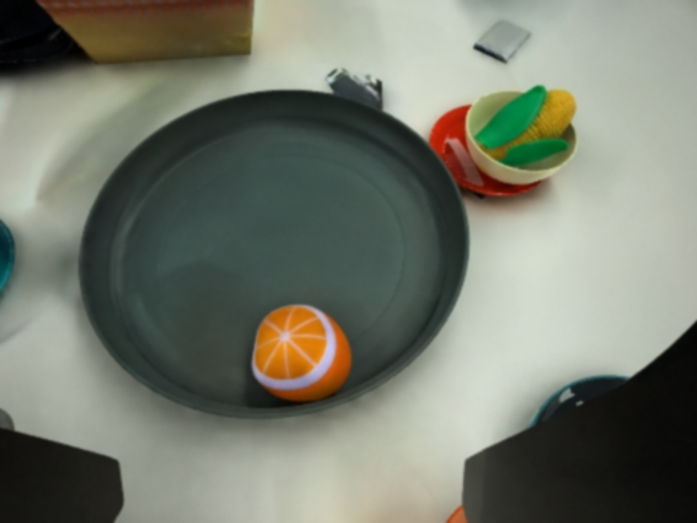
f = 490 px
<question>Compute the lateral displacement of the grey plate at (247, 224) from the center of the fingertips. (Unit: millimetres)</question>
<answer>60 millimetres left to line up with the grey plate at (247, 224).</answer>
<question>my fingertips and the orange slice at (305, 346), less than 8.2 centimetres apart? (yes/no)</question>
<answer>no</answer>
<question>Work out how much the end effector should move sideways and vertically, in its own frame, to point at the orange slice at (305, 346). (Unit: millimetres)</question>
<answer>To line the gripper up with the orange slice at (305, 346) in its own frame, it should move 10 millimetres left and 35 millimetres down.</answer>
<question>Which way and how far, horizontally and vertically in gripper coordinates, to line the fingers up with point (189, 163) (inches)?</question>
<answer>In gripper coordinates, pointing the fingers straight at point (189, 163) calls for a shift of 4.4 inches left and 2.2 inches up.</answer>
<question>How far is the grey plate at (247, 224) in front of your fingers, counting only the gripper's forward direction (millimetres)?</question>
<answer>Around 258 millimetres to go.</answer>
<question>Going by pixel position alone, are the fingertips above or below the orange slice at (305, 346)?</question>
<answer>In the photo, the fingertips are below the orange slice at (305, 346).</answer>
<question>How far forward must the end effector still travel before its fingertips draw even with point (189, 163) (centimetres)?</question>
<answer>Roughly 29.7 centimetres.</answer>
